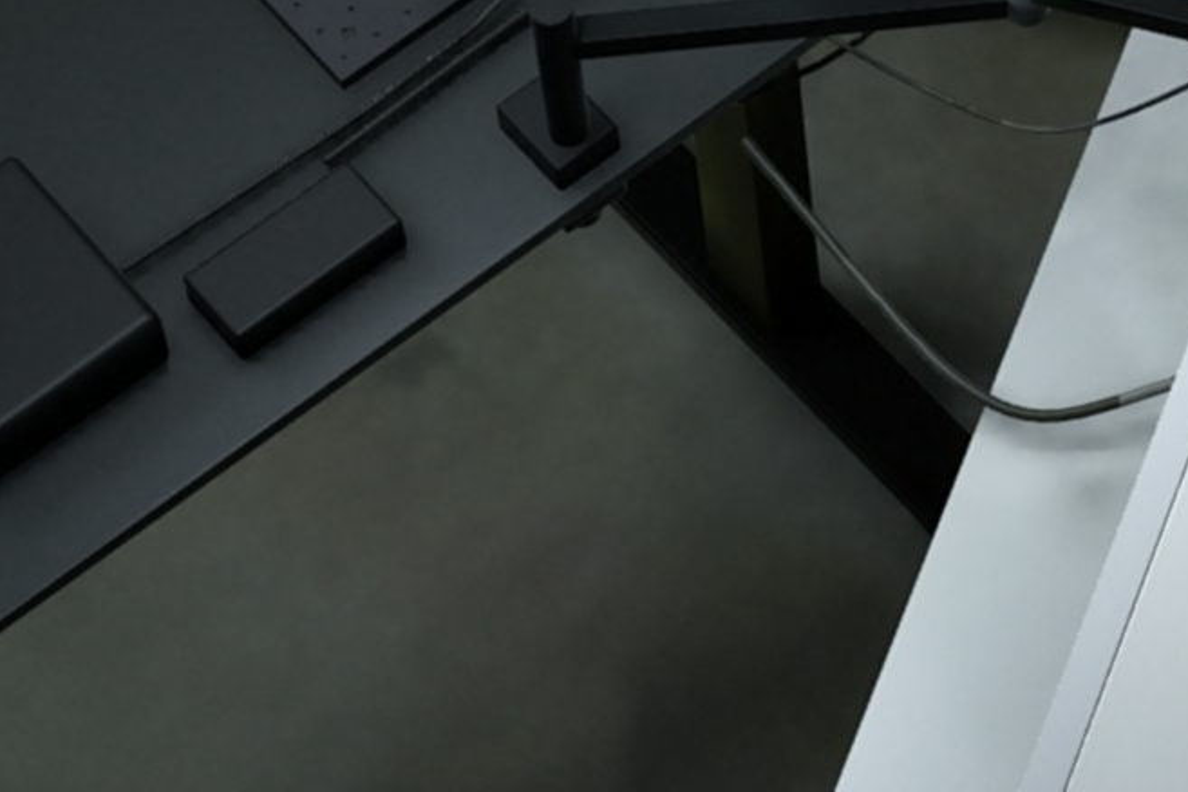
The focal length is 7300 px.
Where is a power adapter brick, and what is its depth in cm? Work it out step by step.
Pixel: (299, 243)
Opposite edges: (207, 321), (382, 199)
Apparent size = sqrt((382 - 207)^2 + (321 - 199)^2) = 213 px
True size ≈ 13.3 cm
Distance from the camera = focal length * true size / apparent size = 7300 * 13.3 / 213 = 455.8 cm
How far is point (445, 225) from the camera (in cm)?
456.9
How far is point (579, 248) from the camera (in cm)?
566.9
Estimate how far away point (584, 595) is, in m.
5.51
